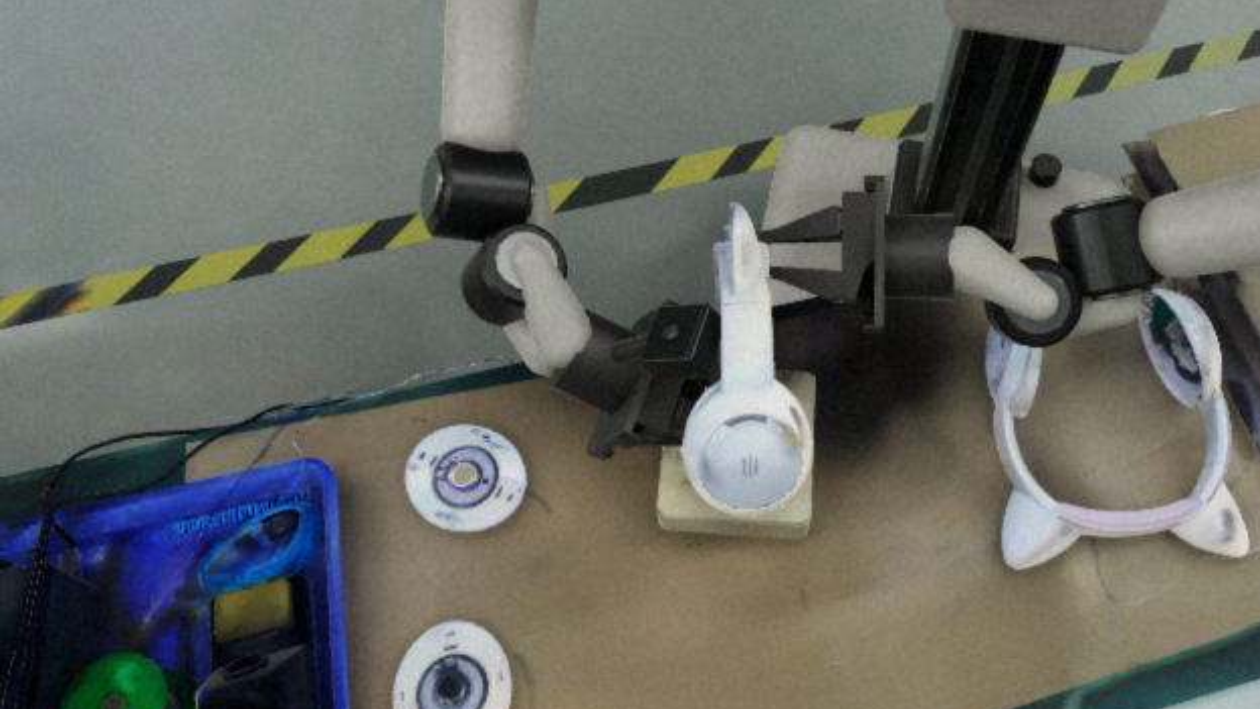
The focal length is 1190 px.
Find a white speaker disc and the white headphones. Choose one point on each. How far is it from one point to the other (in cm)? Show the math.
White speaker disc: pixel (463, 673), depth ≈ 78.1 cm
White headphones: pixel (748, 441), depth ≈ 71.0 cm
Difference across the image ≈ 25.2 cm
Depth difference = 78.1 - 71.0 = 7.1 cm
Straight-line distance = √(difference across the image² + depth difference²) = √(25.2² + 7.1²) = 26.2 cm
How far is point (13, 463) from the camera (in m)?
1.548
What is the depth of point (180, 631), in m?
0.791
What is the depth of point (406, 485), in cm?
84.7
